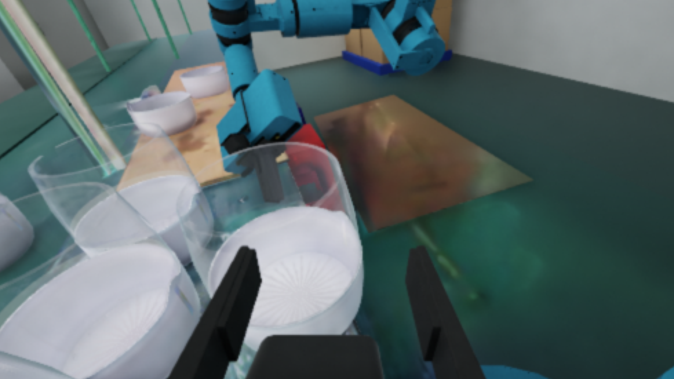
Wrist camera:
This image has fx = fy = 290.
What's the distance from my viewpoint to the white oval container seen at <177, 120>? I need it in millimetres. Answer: I'd say 800 millimetres.
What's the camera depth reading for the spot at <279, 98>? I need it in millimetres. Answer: I'd say 385 millimetres.
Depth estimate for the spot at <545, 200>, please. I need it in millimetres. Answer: Close to 1499 millimetres.
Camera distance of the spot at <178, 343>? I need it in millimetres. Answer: Depth: 292 millimetres.
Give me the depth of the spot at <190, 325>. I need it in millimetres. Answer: 310 millimetres or so.
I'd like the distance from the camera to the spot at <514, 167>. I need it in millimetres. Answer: 1768 millimetres or so.
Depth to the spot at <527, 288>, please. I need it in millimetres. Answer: Estimated at 1113 millimetres.
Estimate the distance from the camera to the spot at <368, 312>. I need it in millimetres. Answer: Depth: 1119 millimetres.
